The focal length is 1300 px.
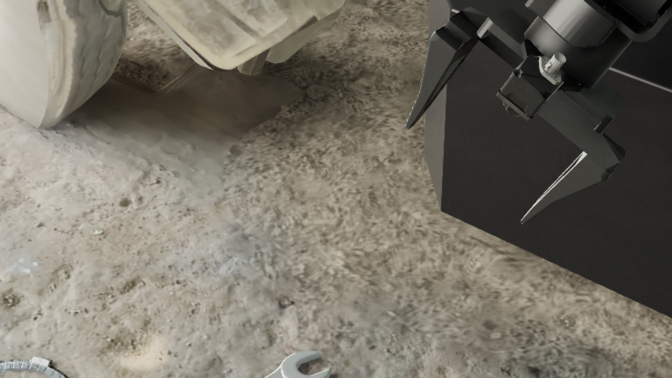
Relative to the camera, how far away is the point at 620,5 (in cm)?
81.1

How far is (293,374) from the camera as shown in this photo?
1.047m

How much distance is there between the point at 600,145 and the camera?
817mm

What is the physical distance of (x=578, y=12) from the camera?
0.796 meters

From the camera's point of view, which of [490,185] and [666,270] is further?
[490,185]

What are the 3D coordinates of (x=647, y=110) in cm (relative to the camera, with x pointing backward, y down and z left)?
(-95.8, -5.8, -23.0)

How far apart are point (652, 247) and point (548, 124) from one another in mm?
127

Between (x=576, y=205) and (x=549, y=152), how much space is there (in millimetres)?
49

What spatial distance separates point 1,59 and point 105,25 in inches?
4.94

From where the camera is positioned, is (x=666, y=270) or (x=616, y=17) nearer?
(x=616, y=17)

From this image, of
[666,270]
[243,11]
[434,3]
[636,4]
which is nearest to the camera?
[636,4]

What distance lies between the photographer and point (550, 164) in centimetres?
104.6

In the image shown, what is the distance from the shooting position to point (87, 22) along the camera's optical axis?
119.1 cm

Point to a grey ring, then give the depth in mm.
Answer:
(45, 367), 1044 mm

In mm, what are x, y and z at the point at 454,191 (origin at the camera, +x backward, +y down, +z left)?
(-1134, 2, -104)

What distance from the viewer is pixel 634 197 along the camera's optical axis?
39.70 inches

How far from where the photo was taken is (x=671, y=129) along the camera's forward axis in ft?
3.127

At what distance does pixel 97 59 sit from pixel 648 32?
24.25 inches
